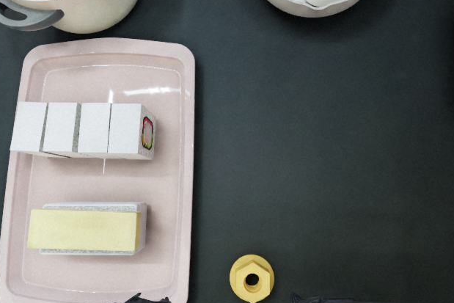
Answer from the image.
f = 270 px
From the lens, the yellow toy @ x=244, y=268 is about 196 mm away.
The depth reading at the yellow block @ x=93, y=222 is 182 mm.
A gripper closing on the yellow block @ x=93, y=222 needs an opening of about 26 mm.
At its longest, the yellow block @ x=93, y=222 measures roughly 77 mm.
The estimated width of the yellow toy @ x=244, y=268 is 34 mm.
